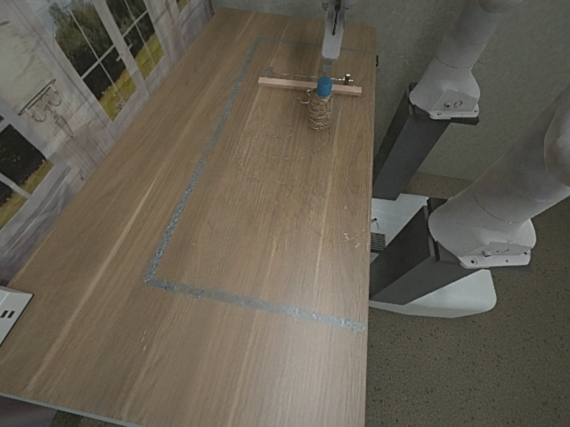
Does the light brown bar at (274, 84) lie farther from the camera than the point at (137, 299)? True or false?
true

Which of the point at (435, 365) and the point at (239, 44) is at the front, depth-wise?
Pretty sure it's the point at (239, 44).

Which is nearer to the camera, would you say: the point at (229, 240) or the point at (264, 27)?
The point at (229, 240) is closest.

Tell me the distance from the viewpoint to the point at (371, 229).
The depth is 118.3 cm.

